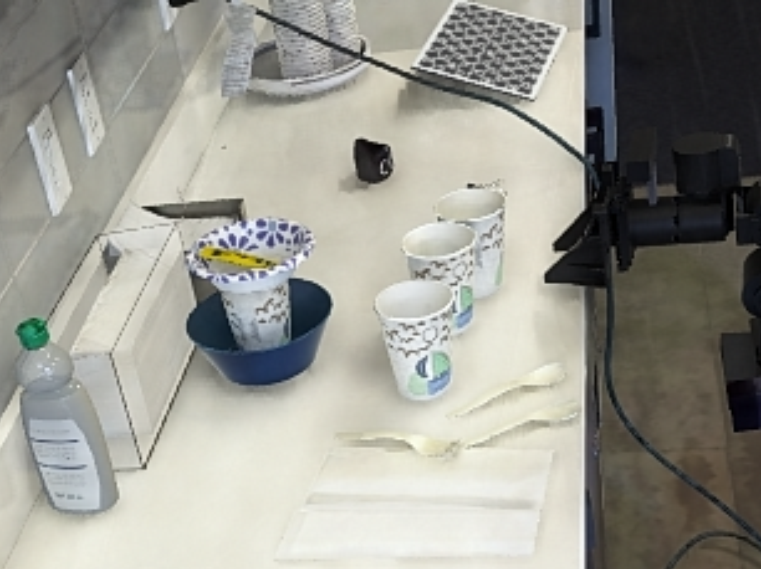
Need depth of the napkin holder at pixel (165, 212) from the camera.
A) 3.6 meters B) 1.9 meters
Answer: B
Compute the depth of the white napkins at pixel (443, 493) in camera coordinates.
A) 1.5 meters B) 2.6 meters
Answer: A
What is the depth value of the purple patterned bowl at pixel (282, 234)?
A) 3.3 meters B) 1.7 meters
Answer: B
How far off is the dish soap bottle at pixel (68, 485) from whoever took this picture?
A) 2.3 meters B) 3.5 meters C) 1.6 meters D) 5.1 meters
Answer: C
